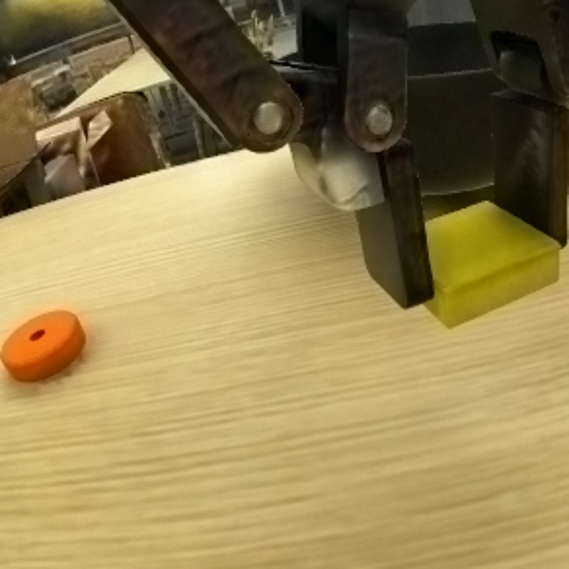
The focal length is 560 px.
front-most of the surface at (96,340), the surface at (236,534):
The surface at (236,534)
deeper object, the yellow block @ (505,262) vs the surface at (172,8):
The yellow block @ (505,262)
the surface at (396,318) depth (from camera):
0.19 metres
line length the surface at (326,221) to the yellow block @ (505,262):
0.16 metres
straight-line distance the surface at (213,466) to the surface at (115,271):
0.15 metres
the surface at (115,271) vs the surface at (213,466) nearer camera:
The surface at (213,466)
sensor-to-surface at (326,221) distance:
0.27 metres
